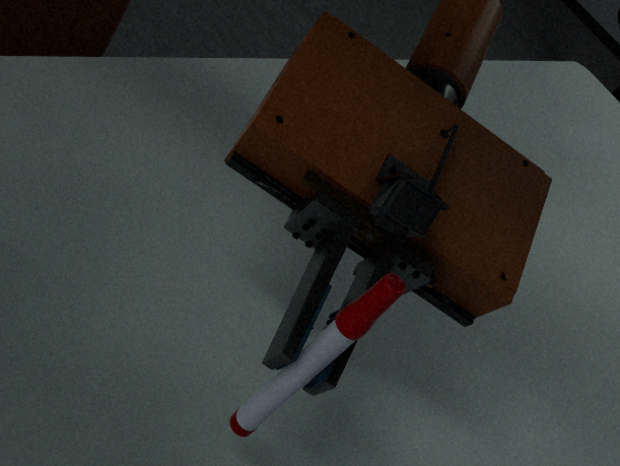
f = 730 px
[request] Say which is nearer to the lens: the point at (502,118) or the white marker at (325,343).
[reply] The white marker at (325,343).
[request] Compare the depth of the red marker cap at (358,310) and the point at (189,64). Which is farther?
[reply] The point at (189,64).
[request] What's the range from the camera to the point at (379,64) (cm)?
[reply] About 38.8 cm.
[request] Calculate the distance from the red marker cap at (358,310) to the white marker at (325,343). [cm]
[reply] About 2.5 cm.
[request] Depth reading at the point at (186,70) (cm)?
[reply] About 61.1 cm.
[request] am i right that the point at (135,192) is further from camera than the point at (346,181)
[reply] Yes.
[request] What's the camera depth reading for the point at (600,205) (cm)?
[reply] About 94.3 cm.
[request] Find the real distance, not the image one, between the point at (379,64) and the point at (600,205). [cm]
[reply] About 64.9 cm.
